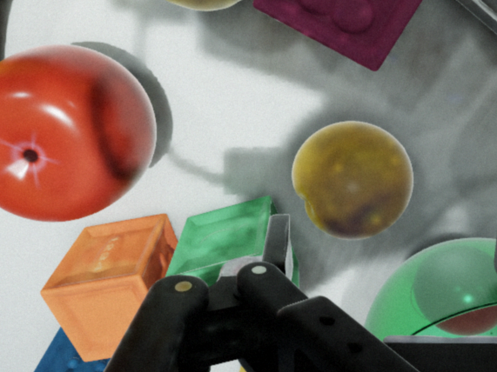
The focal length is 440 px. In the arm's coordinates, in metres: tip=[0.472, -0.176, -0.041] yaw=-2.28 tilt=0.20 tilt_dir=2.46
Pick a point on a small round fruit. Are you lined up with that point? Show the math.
Small round fruit: at (347, 175)
Spot straight below the gripper: (374, 188)
Gap right in the picture ~ -0.012 m
Gap up in the picture ~ 0.005 m
Picture right, in the arm's axes = (cos(yaw), sin(yaw)) = (cos(-2.28), sin(-2.28)) = (-0.651, -0.759)
Picture up, in the arm's axes = (-sin(yaw), cos(yaw)) = (0.759, -0.651)
Move = gap right * picture right + gap up * picture up = -0.012 * (-0.651, -0.759) + 0.005 * (0.759, -0.651) = (0.012, 0.006) m
Target = tip + move = (0.472, -0.176) + (0.012, 0.006) = (0.484, -0.170) m
Length of the move = sqrt(0.012**2 + 0.006**2) = 0.013 m
Lined up (within 0.02 m)? 0.013 < 0.02, so yes
